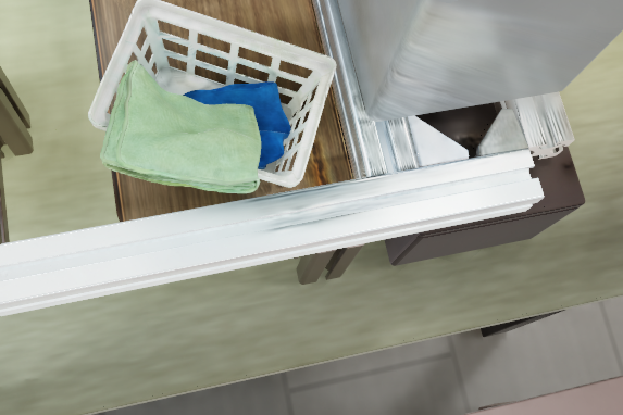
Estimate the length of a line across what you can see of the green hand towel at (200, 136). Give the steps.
True span: about 10.1 cm
Edges: (110, 112), (260, 153)
Span in the image = sqrt((260 - 110)^2 + (153 - 112)^2) = 156 px
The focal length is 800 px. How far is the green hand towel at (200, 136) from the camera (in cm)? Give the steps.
Distance = focal length * true span / span in the image = 800 * 10.1 / 156 = 51.8 cm
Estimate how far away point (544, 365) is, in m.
1.461
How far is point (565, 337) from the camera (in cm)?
148.4
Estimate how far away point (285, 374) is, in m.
1.389
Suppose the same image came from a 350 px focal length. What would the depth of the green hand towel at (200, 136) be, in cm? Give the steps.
Distance = focal length * true span / span in the image = 350 * 10.1 / 156 = 22.7 cm
